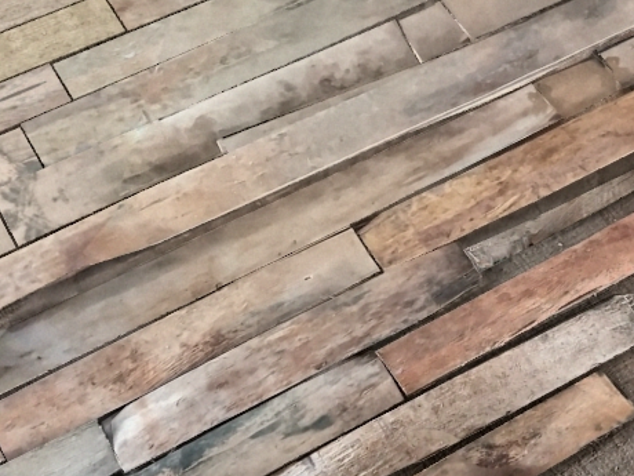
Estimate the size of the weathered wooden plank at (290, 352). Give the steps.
True size ≈ 51.6 cm
Opposite edges: (113, 444), (469, 259)
Size in pixels = √((469 − 113)² + (444 − 259)²) = 401 px
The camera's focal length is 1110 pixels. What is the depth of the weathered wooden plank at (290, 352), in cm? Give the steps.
Depth = focal length × true size / size in pixels = 1110 × 51.6 / 401 = 142.8 cm
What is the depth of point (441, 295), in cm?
143.8
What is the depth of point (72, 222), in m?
1.455
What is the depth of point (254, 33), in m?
1.614
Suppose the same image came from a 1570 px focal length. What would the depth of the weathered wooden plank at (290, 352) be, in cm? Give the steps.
Depth = focal length × true size / size in pixels = 1570 × 51.6 / 401 = 202.0 cm
